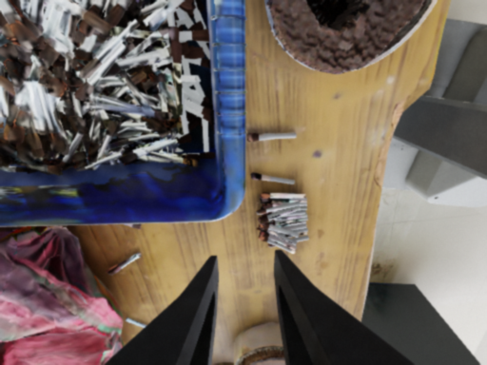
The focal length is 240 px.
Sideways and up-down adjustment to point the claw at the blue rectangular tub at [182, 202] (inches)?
Left 1.3 inches, then up 0.8 inches
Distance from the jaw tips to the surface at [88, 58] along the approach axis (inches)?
~2.3 inches
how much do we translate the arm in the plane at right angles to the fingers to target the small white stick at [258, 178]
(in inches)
Right 0.4 inches, then up 0.1 inches
